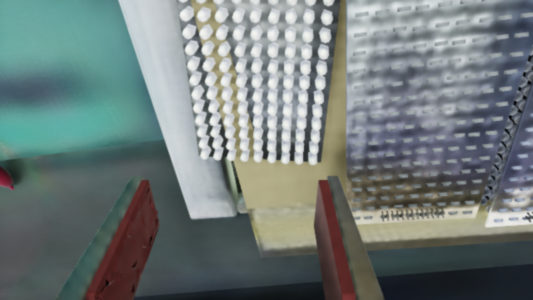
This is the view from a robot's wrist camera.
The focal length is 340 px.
<question>quick check: the point at (52, 47) left or right of the tool tip</question>
<answer>left</answer>
<question>How far in the gripper's pointing direction does the point at (482, 104) lie beyond the fingertips?</question>
<answer>about 42 millimeters</answer>
<question>Lateral offset, tool tip to the point at (482, 104)?</question>
<answer>right by 100 millimeters</answer>
<question>lateral offset of the point at (2, 74) from the gripper fingers?</question>
<answer>left by 142 millimeters</answer>
<question>how far forward must the claw go to be level with the point at (52, 47)</question>
<answer>about 101 millimeters</answer>
